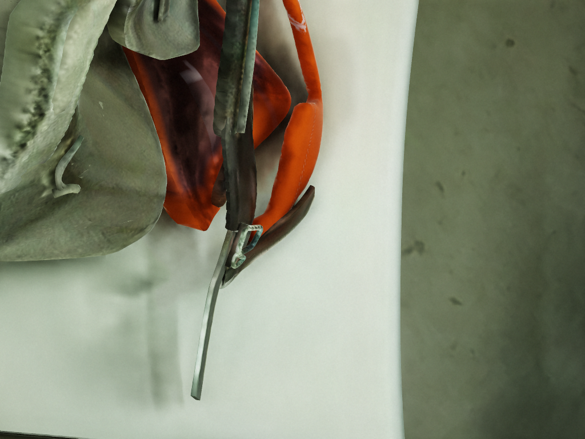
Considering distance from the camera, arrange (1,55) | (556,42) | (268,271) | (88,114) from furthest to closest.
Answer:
(556,42)
(268,271)
(88,114)
(1,55)

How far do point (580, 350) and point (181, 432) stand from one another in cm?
85.3

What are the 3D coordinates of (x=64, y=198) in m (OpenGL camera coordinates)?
(-0.139, 0.013, -0.867)

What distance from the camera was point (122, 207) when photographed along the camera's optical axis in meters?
0.895

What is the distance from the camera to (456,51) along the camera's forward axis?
5.576ft

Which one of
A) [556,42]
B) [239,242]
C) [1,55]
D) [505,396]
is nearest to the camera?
[1,55]

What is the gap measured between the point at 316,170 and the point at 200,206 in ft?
0.318

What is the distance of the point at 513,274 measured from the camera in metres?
1.658

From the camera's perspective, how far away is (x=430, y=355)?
160.9 centimetres

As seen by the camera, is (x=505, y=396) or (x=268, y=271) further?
(x=505, y=396)

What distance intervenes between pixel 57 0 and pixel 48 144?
0.091 m

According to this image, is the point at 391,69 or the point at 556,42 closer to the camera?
the point at 391,69

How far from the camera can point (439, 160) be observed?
1663 mm

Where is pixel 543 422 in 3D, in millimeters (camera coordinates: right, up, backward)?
(288, -232, -1629)

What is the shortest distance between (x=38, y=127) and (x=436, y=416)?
0.894 m

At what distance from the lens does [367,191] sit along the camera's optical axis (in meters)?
1.007

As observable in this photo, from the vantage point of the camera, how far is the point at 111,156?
87.5cm

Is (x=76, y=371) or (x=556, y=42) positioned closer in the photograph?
(x=76, y=371)

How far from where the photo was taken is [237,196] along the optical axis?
91.4cm

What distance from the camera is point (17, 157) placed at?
80.7cm

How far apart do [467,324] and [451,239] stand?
0.100m

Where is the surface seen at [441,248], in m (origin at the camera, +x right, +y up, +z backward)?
(0.172, -0.033, -1.641)

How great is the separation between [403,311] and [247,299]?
0.665 meters
